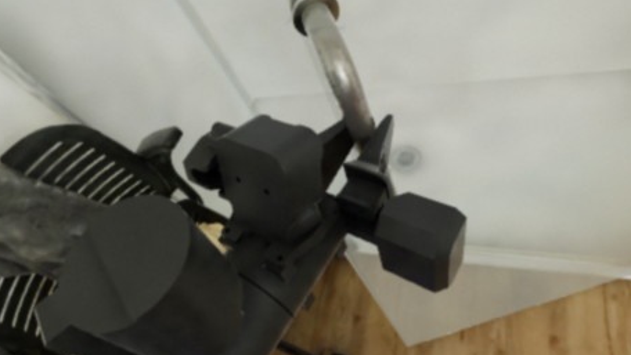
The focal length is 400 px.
The dark gray cloth garment at [39, 225] and the spot at pixel [341, 44]: which is further from the camera?
dark gray cloth garment at [39, 225]
The spot at pixel [141, 247] and the spot at pixel [31, 185]: which is further from the camera?
spot at pixel [31, 185]
The spot at pixel [352, 308] and the black office chair at [24, 351]: which is further from the camera?
spot at pixel [352, 308]
The spot at pixel [234, 328] and the spot at pixel [467, 348]: which is further from the camera?
spot at pixel [467, 348]
Estimate depth: the spot at pixel [184, 348]. (in centimeters) Digits only.
15.8
In the actual world, the dark gray cloth garment at [39, 225] is how far from the black office chair at [24, 351]? (in centimeters) Digits only.
24.8
The spot at pixel [234, 328] and the spot at pixel [341, 44]: distance? (in centimeters) Digits only.
16.8
What is the distance between the spot at pixel [31, 185] and the spot at pixel [467, 348], measured point to point? (in centimeters) Digits only.
117.3
